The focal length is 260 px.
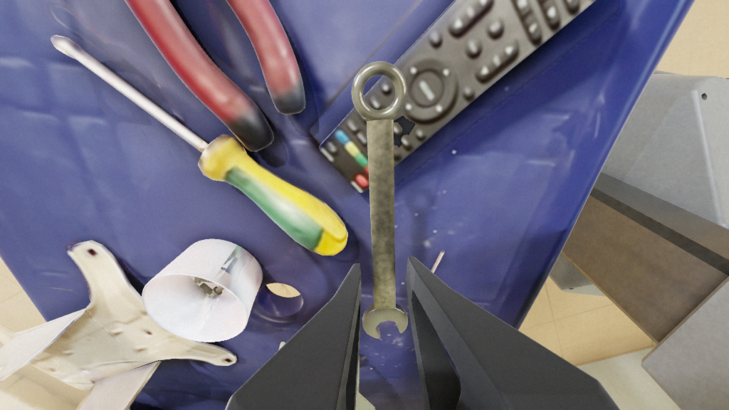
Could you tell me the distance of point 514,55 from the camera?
12.7 centimetres

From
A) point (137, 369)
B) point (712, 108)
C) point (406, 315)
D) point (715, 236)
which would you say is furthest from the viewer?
point (712, 108)

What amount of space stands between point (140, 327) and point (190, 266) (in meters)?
0.11

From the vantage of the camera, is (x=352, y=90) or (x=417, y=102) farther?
(x=417, y=102)

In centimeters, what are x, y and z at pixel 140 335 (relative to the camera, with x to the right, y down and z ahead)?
(-19.1, 11.1, 22.4)

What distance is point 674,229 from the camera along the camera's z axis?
1.024ft

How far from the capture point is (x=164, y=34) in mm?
123

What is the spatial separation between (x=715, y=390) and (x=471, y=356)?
0.38 m

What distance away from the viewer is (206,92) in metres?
0.14

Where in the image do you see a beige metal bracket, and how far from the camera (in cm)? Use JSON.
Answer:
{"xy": [134, 339], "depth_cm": 22.7}

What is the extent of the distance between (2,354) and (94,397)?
0.255 feet

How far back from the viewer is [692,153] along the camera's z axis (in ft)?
1.41

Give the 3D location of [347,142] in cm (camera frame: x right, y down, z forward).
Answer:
(-0.9, -3.5, 14.8)

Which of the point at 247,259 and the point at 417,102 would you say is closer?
the point at 417,102

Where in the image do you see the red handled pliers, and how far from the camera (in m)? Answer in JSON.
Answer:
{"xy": [211, 76], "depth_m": 0.133}

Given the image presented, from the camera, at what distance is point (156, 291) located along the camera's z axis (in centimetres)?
18.0

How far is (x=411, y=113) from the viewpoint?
140mm

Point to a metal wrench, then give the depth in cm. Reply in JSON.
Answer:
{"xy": [384, 191], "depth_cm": 9.9}

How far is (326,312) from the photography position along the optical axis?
75 mm

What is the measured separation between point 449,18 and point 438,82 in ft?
0.09
